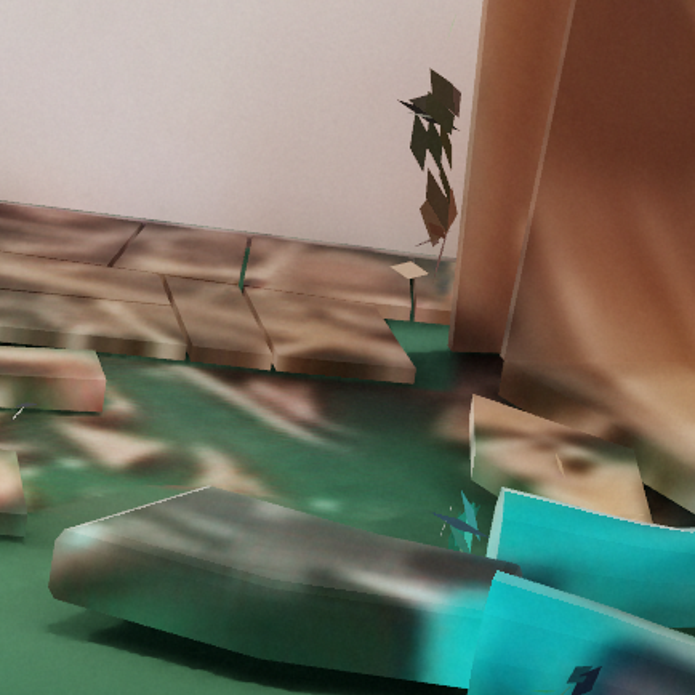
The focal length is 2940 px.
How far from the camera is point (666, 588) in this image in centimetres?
37.1

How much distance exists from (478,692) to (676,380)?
16.2 centimetres

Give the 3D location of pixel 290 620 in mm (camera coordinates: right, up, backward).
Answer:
(-7, -32, -343)

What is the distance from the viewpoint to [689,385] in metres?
0.486

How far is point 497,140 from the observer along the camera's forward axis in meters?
0.498

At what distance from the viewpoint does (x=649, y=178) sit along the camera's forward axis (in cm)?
47.8

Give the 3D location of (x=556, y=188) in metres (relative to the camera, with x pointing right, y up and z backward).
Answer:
(0.034, 0.026, -0.471)

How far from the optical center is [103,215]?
57.9 cm

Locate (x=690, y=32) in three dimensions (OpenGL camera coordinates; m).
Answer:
(0.055, 0.050, -0.467)

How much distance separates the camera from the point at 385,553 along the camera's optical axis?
14.15 inches

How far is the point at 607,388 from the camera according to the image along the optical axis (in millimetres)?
476

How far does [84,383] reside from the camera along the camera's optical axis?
0.441 meters

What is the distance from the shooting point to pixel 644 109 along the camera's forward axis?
47.1cm
